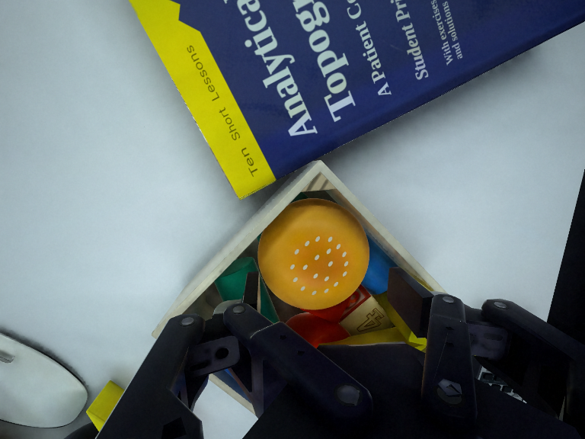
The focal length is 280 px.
> Is the orange round toy at column 312, row 245 more in the foreground than the spot at column 107, row 255? (Y/N)
Y
> Is the spot at column 474, row 402 more in the foreground than the spot at column 563, row 10? (Y/N)
Y
> Is the spot at column 500, row 366 more in the foreground than the spot at column 80, row 238? (Y/N)
Y
> Is the spot at column 409, row 12 more in the foreground than the spot at column 261, row 374? (Y/N)
N
> Distance of the spot at column 474, row 402 relative to the orange round toy at column 312, row 245? Reply in plain English.
Close to 4.1 inches.
> Not the pixel distance, the real one: how far is the spot at column 261, row 374 from the spot at column 500, row 366? Reply in plain English.
It comes to 3.8 inches.
